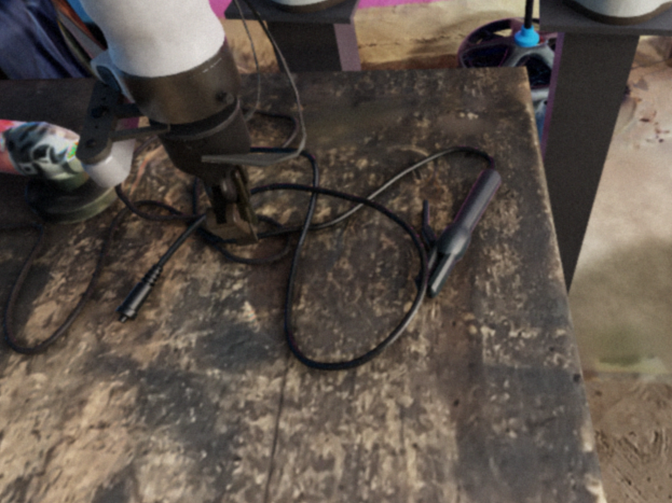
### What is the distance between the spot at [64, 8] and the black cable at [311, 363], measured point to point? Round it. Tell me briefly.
Around 116 centimetres, point to point.

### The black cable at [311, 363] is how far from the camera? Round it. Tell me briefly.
58 centimetres.

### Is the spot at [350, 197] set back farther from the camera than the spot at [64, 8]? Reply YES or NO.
NO

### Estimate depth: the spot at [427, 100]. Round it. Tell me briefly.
Around 84 centimetres.

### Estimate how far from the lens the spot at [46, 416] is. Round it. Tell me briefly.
It's 62 centimetres away.

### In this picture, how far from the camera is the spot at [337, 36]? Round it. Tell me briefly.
108 centimetres or so.

